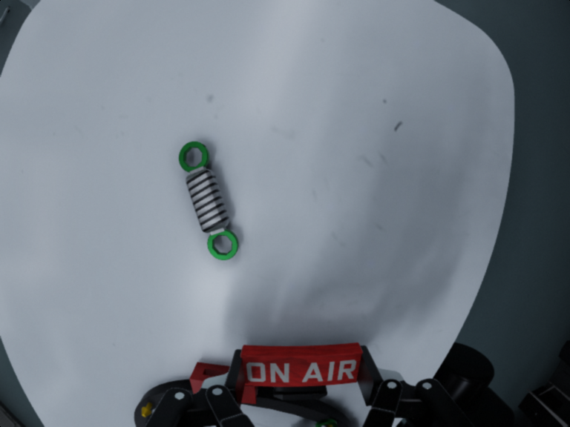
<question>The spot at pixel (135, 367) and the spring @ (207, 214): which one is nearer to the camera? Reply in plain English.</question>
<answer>The spring @ (207, 214) sits closer.</answer>
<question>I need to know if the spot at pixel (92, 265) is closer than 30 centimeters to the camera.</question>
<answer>yes</answer>
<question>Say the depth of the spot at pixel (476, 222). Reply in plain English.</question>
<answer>Its depth is about 14.2 centimeters.</answer>
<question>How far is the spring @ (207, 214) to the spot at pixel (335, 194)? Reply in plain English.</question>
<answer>Roughly 7.3 centimeters.</answer>
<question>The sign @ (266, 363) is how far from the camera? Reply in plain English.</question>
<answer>Estimated at 12.6 centimeters.</answer>
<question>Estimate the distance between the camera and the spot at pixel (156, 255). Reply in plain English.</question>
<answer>I'd estimate 14.4 centimeters.</answer>
